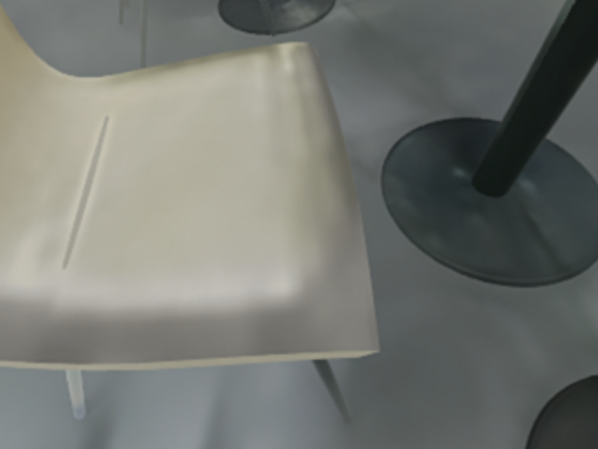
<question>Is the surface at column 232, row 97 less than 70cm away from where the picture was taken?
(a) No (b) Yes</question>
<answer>b</answer>
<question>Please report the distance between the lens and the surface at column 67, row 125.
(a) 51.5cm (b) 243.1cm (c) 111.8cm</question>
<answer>a</answer>
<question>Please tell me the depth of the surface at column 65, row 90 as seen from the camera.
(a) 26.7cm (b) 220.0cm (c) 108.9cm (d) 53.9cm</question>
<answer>d</answer>
